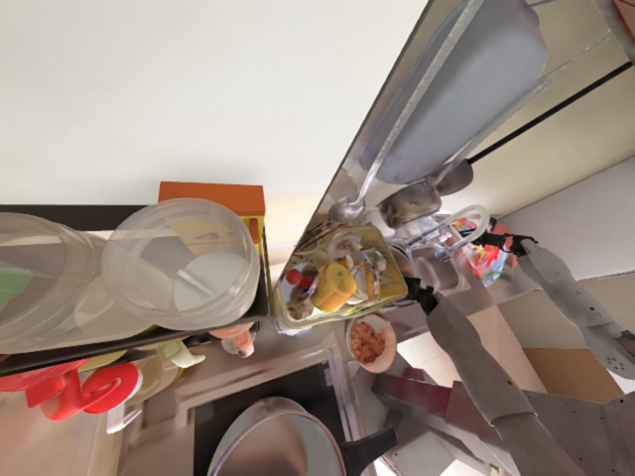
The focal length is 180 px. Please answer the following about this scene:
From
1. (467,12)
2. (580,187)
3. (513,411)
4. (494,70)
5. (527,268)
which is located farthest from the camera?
(580,187)

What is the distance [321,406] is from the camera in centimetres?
55.7

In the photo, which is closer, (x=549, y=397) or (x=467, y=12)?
(x=467, y=12)

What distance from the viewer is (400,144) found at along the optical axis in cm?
33.1

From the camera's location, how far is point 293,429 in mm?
458

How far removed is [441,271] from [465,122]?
1.084 m

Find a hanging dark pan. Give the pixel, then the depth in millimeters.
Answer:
(465,175), 480 millimeters

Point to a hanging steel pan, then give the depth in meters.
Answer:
(412, 195), 0.451 meters

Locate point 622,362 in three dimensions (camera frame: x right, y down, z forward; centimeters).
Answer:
(96.4, 39.3, 58.1)

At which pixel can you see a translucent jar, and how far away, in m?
(160, 246), 0.120 m

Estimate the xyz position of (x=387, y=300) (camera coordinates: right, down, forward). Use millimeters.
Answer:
(231, 208, 607)

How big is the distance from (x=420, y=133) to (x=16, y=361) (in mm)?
511

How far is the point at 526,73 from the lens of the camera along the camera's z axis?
0.268 meters

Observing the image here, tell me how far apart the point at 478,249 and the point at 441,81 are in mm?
1270

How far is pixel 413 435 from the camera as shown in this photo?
908mm

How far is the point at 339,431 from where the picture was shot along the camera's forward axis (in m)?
0.543

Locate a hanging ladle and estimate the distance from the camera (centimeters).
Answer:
(344,211), 38.2 centimeters

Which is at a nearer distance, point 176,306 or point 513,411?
point 176,306

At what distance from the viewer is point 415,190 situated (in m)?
0.450

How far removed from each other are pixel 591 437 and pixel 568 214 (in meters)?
1.516

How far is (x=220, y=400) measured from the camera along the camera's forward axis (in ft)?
1.602
